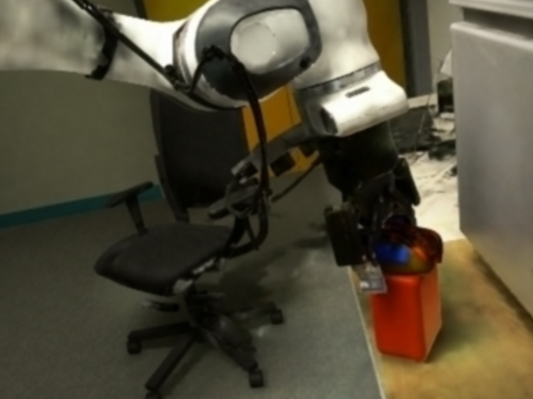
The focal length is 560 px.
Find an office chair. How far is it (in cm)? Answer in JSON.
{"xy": [182, 144], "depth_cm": 204.9}
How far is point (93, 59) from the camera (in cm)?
52.5
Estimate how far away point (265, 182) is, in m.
0.405
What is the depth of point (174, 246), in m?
2.009
